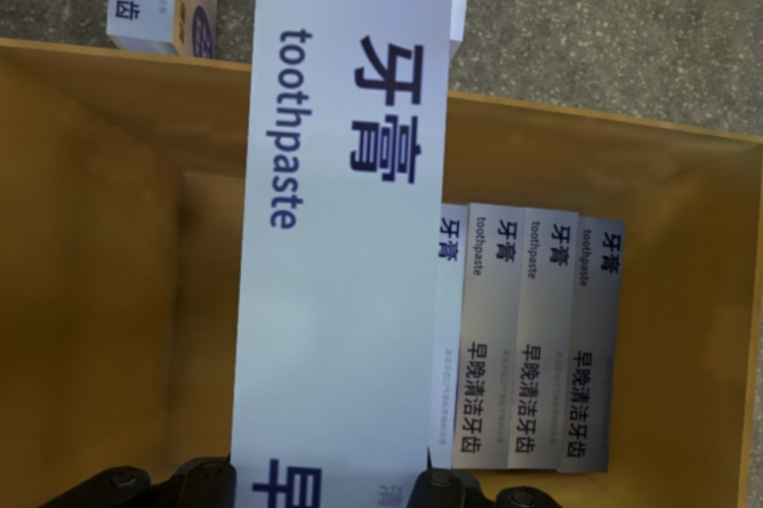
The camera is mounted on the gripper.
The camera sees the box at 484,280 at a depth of 0.39 metres.
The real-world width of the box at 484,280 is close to 0.05 metres.
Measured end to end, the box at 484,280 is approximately 0.23 metres.
